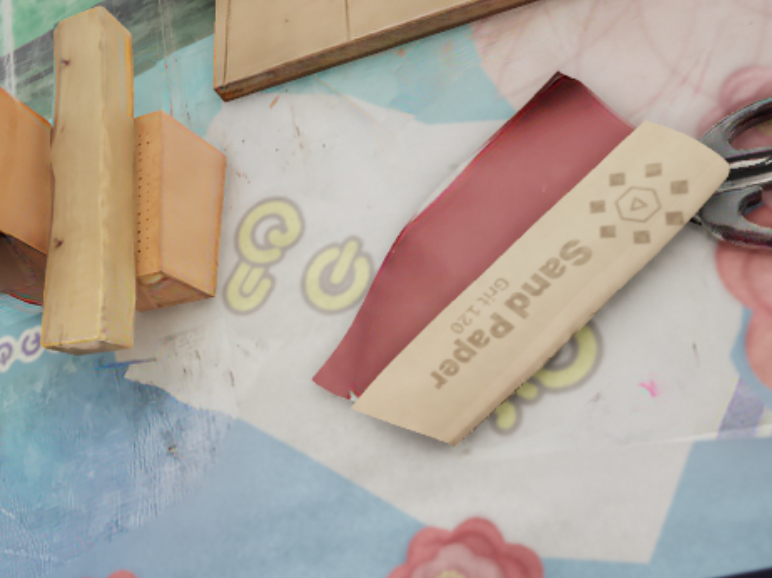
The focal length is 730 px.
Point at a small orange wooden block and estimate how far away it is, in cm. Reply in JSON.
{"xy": [166, 236], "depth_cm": 43.8}
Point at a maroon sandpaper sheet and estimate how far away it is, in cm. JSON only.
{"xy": [460, 258], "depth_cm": 41.3}
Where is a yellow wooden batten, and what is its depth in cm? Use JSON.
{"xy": [81, 109], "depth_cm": 43.6}
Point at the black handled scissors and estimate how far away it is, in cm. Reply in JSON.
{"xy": [744, 233], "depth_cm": 35.6}
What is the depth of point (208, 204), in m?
0.479
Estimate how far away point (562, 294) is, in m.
0.361
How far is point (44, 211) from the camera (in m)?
0.437
